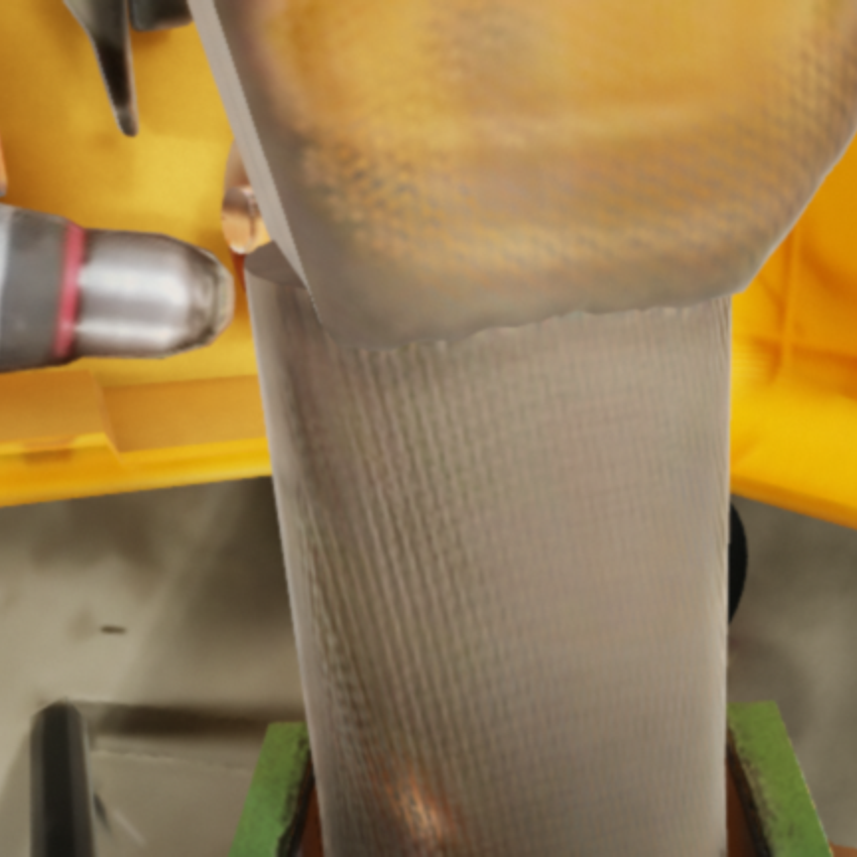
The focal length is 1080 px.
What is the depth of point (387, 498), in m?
0.093
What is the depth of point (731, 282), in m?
0.089
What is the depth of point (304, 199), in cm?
8.1
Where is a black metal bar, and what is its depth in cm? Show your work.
Position in the image: (52, 774)
Opposite edges: (30, 776), (90, 776)
Size in the image = 90 - 30 = 60 px
Physical size ≈ 5.9 cm
Depth = focal length * physical size / size in the image = 1080 * 5.9 / 60 = 106.2 cm
